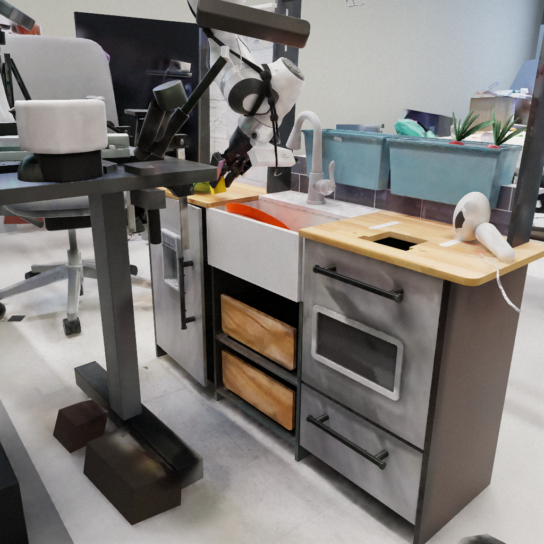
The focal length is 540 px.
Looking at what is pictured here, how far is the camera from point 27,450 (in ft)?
4.31

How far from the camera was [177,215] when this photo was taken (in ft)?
4.75

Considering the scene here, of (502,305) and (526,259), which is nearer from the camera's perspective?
(526,259)

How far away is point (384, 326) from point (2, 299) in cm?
183.3

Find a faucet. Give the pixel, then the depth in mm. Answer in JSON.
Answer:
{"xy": [317, 158], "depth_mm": 1298}

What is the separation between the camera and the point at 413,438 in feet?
3.26

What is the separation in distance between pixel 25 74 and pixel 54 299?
899 mm

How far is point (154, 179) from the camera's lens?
89.8 cm

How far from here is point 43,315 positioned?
209.3 cm

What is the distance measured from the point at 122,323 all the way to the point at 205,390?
0.45 m

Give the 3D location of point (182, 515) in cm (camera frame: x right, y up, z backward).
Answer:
(-18.7, -50.8, -111.9)

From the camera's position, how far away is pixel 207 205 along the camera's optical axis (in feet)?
4.38

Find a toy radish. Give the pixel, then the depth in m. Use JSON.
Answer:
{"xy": [457, 135], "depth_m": 1.091}

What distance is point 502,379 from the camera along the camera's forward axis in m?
1.11

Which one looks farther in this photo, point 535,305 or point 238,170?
point 535,305

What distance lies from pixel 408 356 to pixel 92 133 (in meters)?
0.65

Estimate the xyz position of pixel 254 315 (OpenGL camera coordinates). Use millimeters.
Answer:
(-42, -106, -1311)

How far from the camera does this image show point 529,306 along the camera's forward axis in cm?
225.7

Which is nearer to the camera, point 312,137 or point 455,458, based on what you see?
point 455,458
